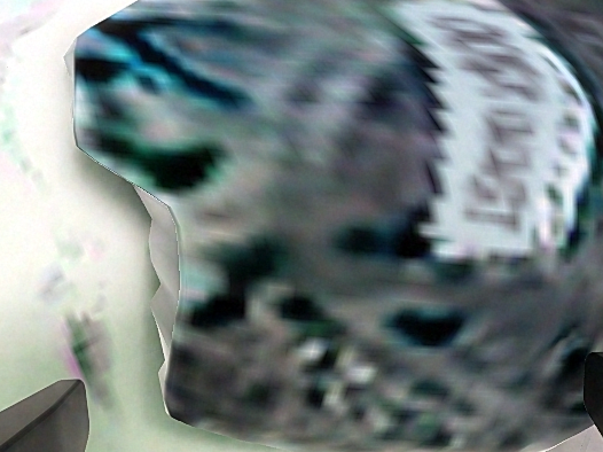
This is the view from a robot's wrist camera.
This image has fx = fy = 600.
The distance from the fingertips to pixel 269,360 is 1.3 centimeters.
Pixel 539,154 lies to the gripper's right.
Along where the gripper points, the separation between its tips and pixel 539,154 is 0.5 centimeters.
